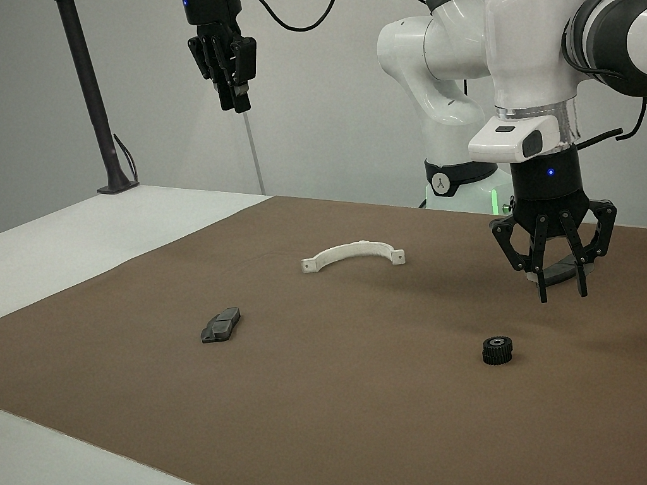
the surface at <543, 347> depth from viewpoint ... 1.26 m
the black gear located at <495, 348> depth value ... 1.23 m
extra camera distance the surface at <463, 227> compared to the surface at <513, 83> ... 0.59 m
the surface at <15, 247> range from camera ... 2.08 m
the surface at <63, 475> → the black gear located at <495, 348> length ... 0.49 m
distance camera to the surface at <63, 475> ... 1.16 m
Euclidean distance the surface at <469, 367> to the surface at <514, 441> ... 0.18 m
